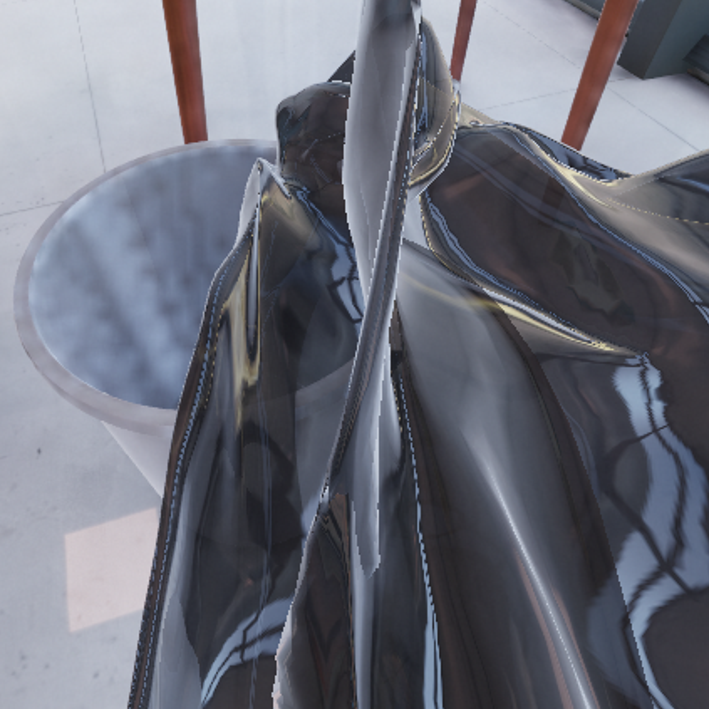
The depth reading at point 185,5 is 39.7 cm.
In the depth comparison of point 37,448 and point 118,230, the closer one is point 118,230.
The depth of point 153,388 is 44.4 cm.
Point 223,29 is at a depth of 101.6 cm.
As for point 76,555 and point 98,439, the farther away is point 98,439.
